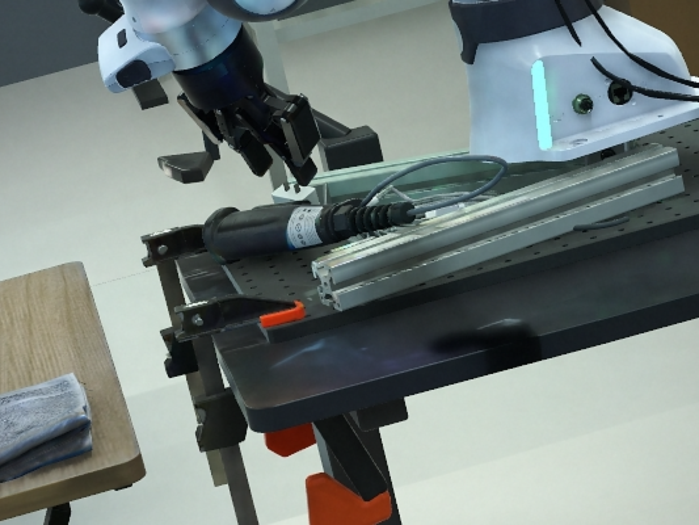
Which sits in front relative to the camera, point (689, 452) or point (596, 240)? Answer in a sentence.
Of point (689, 452) and point (596, 240), the one in front from the camera's view is point (596, 240).
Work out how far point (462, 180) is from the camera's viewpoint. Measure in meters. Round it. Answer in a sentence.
From the viewpoint of this photo, point (462, 180) is 2.4 m away.
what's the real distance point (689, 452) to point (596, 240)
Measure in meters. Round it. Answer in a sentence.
The real-world distance between point (689, 452) and point (596, 240) is approximately 1.5 m.
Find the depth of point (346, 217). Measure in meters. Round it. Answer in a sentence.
The z-distance from the camera to point (346, 217) is 2.3 m.
